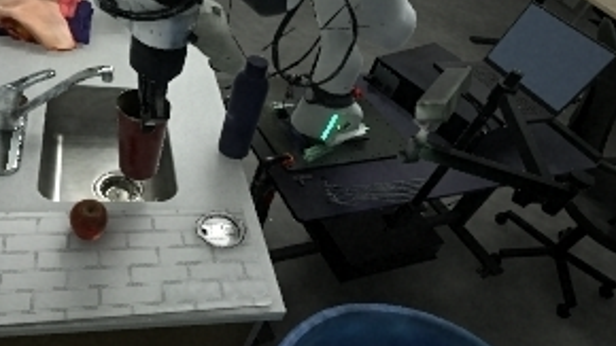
Question: Compare the depth of the faucet spout at (39, 100) and the office chair at (612, 219); which is closer to the camera?
Answer: the faucet spout

Question: In three-dimensional space, how far apart are point (442, 315) and the faucet spout at (39, 100)?
Answer: 180.2 cm

Question: Is the orange cloth at (45, 24) nearer to the camera than the dark red tumbler at (143, 151), or the other way round?
Answer: the dark red tumbler

Question: Checking: how far is the white brick pattern mat at (15, 262) from my camera right now?
Answer: 65.5 cm

Question: what is the distance from camera to point (385, 94) minus the distance to point (141, 185)
Answer: 62.9 cm

Question: Is it point (43, 264) or point (319, 260) that's closer to the camera?
Answer: point (43, 264)

Question: What distance separates the white brick pattern mat at (15, 262) from the office chair at (612, 219)?
Answer: 211.2 cm

Question: Of the two, point (287, 136) and point (394, 334), which is closest to the camera?
Answer: point (394, 334)

